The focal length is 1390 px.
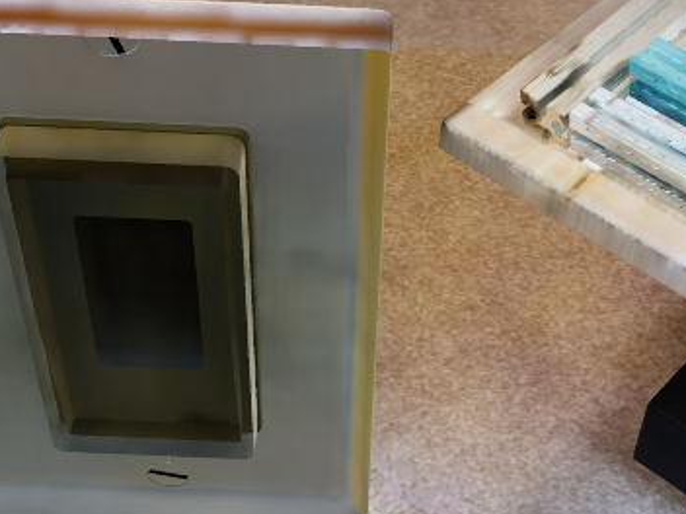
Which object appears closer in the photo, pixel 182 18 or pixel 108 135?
pixel 182 18

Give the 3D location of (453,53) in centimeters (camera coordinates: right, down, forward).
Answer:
(17.2, -31.9, 216.0)

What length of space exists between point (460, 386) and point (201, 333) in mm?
1508

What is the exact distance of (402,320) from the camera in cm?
178.2

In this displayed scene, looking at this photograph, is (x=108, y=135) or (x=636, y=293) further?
(x=636, y=293)

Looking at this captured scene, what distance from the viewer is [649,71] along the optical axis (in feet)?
3.131

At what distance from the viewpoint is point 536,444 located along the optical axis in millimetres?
1652

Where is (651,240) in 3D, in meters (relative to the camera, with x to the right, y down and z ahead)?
(0.200, -0.011, 0.891)

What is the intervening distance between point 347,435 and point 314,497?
0.020 m

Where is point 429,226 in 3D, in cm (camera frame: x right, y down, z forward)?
(11.9, -4.1, 189.8)

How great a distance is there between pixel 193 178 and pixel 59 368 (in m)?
0.052

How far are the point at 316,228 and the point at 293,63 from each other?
0.098ft

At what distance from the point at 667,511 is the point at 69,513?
142.9 cm

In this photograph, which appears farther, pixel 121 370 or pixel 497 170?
pixel 497 170

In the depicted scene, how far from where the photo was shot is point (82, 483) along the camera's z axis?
24.7 centimetres

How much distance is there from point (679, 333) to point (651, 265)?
2.984ft

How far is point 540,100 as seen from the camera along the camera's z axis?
3.080 ft

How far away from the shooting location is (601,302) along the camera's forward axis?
71.18 inches

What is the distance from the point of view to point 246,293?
0.198 meters

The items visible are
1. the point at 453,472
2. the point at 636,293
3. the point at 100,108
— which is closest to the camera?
the point at 100,108

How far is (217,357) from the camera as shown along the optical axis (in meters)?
0.217

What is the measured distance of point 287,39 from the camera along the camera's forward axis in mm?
157

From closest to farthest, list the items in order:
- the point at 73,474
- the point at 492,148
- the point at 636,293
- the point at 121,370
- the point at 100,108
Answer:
the point at 100,108 → the point at 121,370 → the point at 73,474 → the point at 492,148 → the point at 636,293
